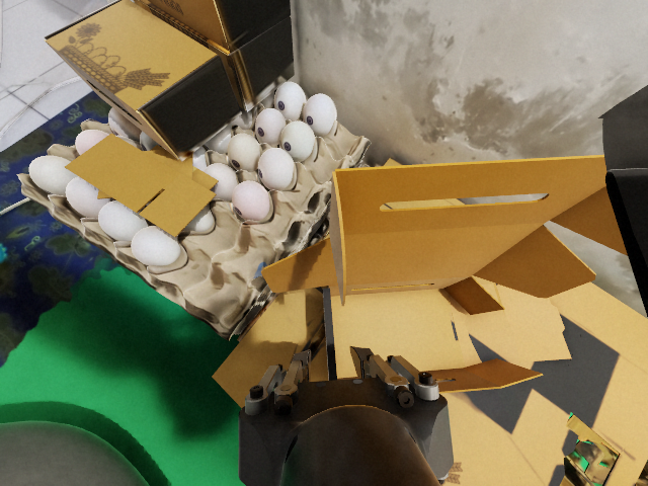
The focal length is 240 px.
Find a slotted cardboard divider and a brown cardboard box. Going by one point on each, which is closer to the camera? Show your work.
Slotted cardboard divider: at (114, 155), depth ~ 24.7 cm
Brown cardboard box: at (498, 236), depth ~ 16.4 cm
Compare the depths: 16.4 < 24.7
Answer: brown cardboard box
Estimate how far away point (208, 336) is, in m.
0.410
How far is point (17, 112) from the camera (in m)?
0.575
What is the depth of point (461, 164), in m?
0.098
